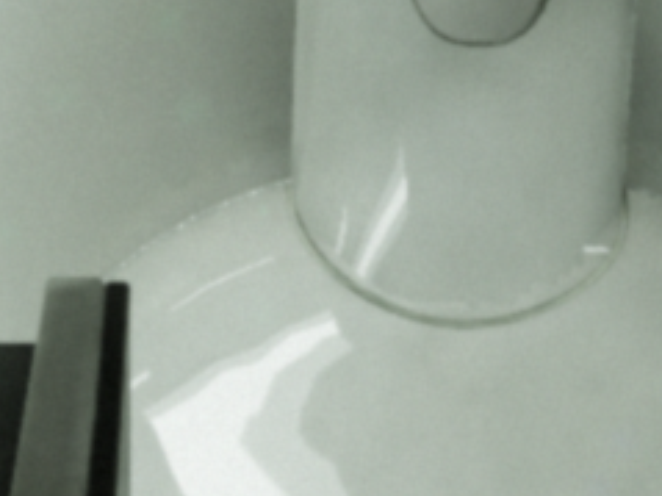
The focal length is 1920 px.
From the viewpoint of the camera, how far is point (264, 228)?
8.59 inches

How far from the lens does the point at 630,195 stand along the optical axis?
222 mm

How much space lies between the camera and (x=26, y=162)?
9.99 inches

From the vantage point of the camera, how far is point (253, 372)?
219mm

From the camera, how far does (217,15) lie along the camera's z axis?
0.247 metres

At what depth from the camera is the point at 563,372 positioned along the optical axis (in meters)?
0.219

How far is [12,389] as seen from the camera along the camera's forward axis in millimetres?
142

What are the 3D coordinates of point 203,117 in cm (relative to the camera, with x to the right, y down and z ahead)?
(-1.5, -1.6, 23.3)

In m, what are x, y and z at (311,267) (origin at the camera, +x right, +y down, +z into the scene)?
(-0.002, 0.002, 0.216)

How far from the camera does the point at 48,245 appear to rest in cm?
23.8

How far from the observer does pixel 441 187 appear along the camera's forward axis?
8.35 inches
